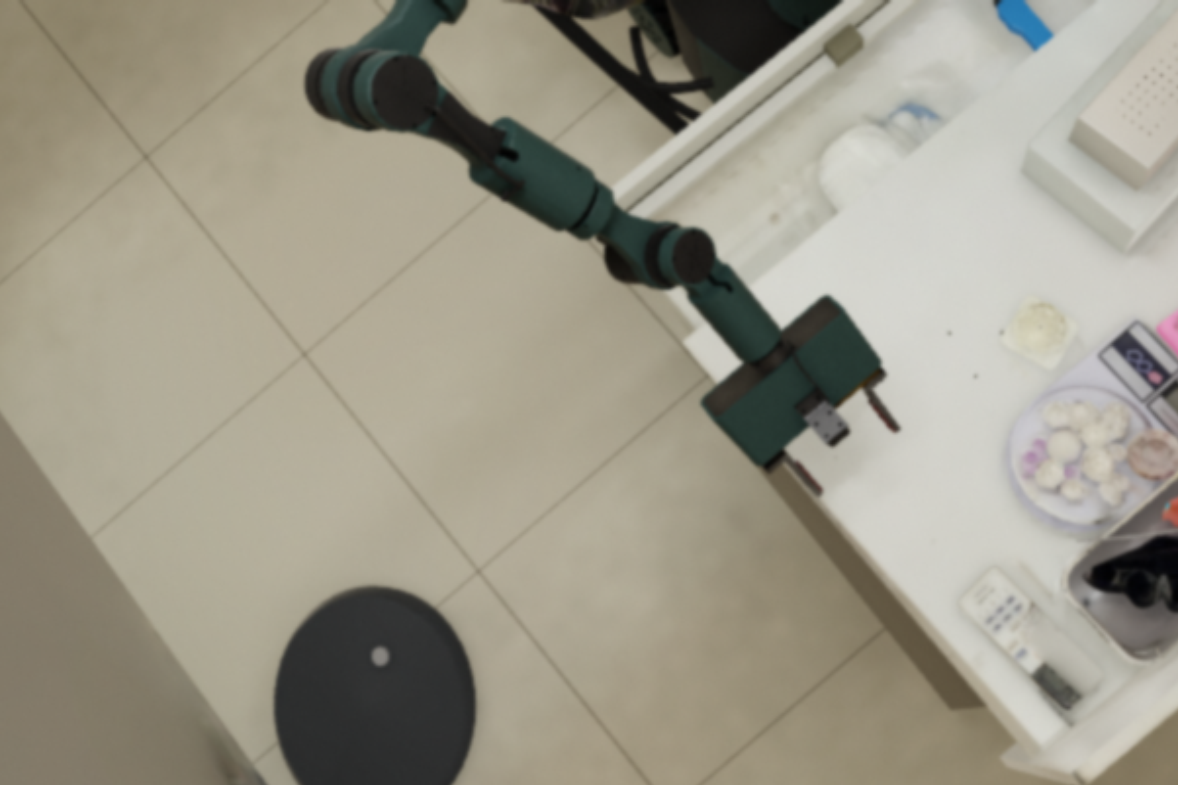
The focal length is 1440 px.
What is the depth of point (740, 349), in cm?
128.5
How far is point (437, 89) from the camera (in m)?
1.104
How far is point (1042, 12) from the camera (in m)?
1.696
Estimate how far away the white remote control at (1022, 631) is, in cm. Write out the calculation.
True size ≈ 15.1 cm
Opposite edges: (974, 583), (1085, 694)
Size in the image = √((1085 - 974)² + (694 - 583)²) = 157 px
Depth = focal length × true size / size in the image = 1440 × 15.1 / 157 = 138.5 cm
